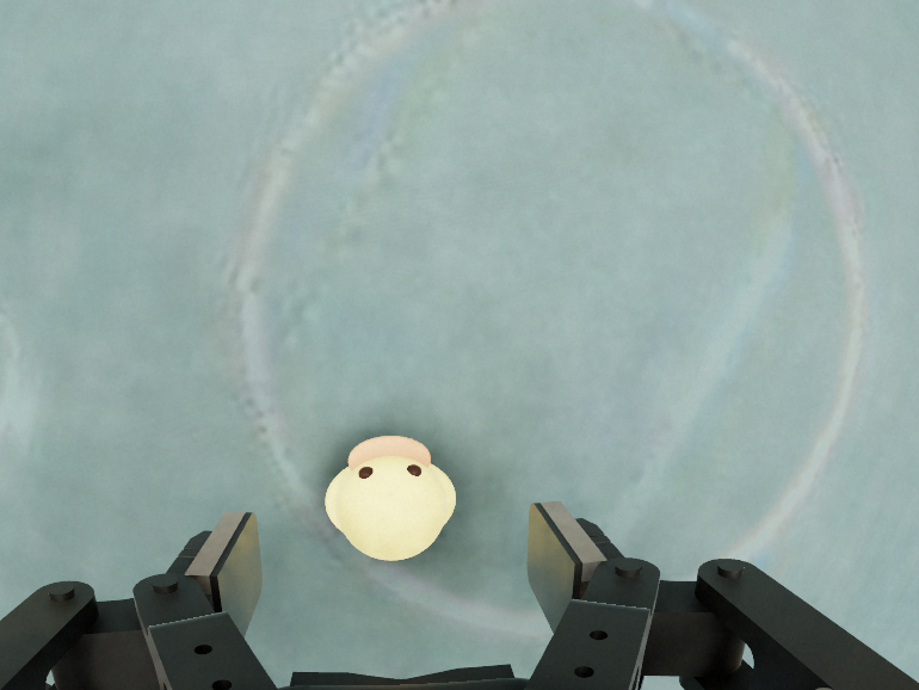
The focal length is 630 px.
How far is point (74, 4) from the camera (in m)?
0.175
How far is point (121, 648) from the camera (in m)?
0.094
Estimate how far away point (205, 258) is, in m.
0.183
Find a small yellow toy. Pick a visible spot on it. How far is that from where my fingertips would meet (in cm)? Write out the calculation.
Where the fingertips would meet: pixel (394, 547), depth ≈ 14.6 cm
Small yellow toy: pixel (395, 519), depth ≈ 15.5 cm
Ahead = object depth − fingertip depth = 15.5 − 14.6 = 0.9 cm
Right of the fingertips ≈ 0.0 cm
Down from the fingertips ≈ -0.4 cm
Straight-line distance = √(ahead² + right² + down²) = √(0.9² + 0.0² + (-0.4)²) = 1.0 cm
